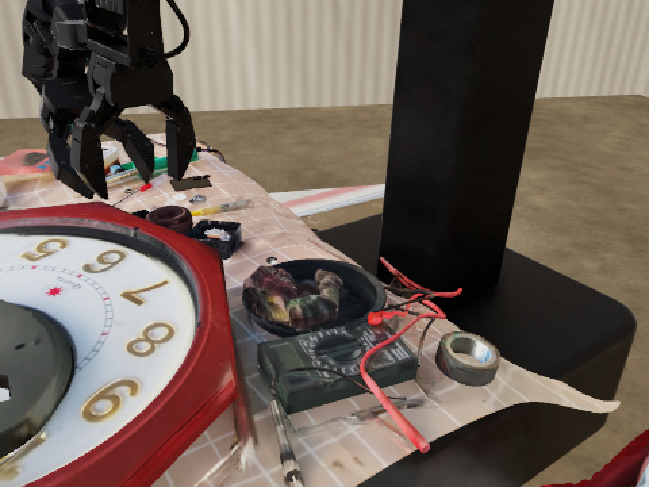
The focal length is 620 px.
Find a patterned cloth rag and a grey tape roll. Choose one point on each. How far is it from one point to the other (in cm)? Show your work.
Patterned cloth rag: pixel (281, 298), depth: about 62.3 cm
Grey tape roll: pixel (450, 346), depth: about 59.1 cm
Offset across the image: about 16.9 cm
Depth offset = 62.3 - 59.1 = 3.2 cm
Straight-line distance = sqrt(offset across the image^2 + depth offset^2) = sqrt(16.9^2 + 3.2^2) = 17.2 cm
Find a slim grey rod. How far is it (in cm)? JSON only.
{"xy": [288, 466], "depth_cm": 44.7}
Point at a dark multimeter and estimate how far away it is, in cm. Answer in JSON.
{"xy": [345, 360], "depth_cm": 53.5}
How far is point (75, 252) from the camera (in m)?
0.634
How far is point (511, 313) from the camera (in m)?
1.043
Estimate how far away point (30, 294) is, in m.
0.573
